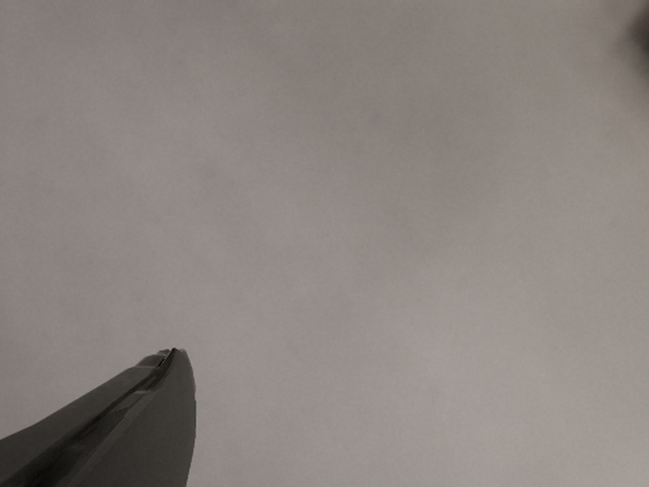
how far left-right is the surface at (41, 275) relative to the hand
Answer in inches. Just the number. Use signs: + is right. -4.0
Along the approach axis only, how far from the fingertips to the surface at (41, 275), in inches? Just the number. 3.1
